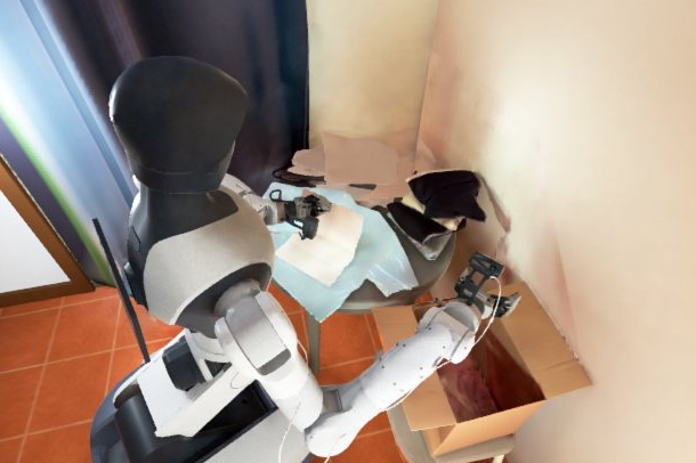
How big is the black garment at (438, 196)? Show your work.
Physical size ≈ 19.7 cm
Endpoints: (414, 196), (478, 196)
Size in pixels = 478 - 414 = 64 px
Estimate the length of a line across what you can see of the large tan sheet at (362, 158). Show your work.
Physical size ≈ 29.0 cm
Endpoints: (325, 157), (398, 159)
Size in pixels = sqrt((398 - 325)^2 + (159 - 157)^2) = 73 px
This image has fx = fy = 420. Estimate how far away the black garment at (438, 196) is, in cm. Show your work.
Distance = focal length * physical size / size in pixels = 420 * 19.7 / 64 = 129.3 cm
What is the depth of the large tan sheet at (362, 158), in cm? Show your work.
Distance = focal length * physical size / size in pixels = 420 * 29.0 / 73 = 166.8 cm
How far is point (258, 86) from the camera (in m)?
1.50
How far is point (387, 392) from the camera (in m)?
0.84
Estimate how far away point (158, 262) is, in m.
0.76
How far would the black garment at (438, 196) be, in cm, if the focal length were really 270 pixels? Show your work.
Distance = focal length * physical size / size in pixels = 270 * 19.7 / 64 = 83.1 cm
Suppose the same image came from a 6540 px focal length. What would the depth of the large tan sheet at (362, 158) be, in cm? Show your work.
Distance = focal length * physical size / size in pixels = 6540 * 29.0 / 73 = 2598.1 cm
